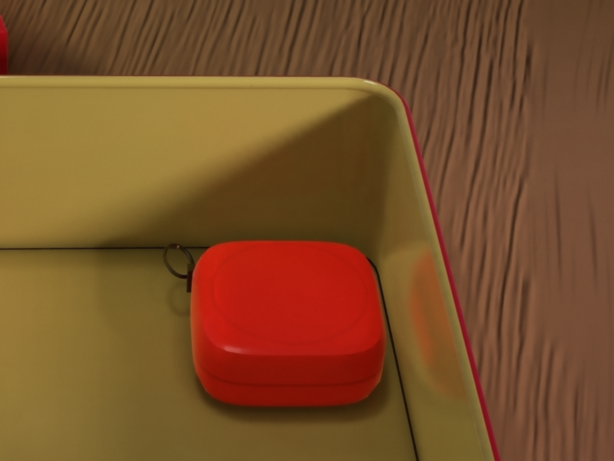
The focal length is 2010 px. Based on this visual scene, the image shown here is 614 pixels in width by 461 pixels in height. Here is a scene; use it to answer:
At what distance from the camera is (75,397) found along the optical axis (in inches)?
19.05

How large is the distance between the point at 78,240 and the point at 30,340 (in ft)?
0.127

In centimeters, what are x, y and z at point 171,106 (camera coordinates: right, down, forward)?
(-3.4, -3.1, 50.4)

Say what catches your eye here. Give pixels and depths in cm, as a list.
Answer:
- red rounded square case [311,336]: 47.8 cm

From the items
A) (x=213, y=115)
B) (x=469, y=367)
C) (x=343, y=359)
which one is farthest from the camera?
(x=213, y=115)

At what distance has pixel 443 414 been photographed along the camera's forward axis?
447 mm

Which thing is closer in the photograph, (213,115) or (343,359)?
(343,359)

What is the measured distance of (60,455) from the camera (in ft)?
1.535

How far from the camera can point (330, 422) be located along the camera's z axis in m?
0.484

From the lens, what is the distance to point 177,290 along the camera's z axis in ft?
1.700

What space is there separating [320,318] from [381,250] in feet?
0.156

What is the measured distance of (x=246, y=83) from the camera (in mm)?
501

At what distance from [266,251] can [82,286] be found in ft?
0.166

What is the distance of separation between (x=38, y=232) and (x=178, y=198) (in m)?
0.038

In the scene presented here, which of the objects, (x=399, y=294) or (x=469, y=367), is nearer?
(x=469, y=367)

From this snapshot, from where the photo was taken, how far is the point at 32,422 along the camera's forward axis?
1.561ft

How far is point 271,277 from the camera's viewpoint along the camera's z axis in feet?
1.621

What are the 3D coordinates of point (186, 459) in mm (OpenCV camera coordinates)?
(-28, 54, 470)
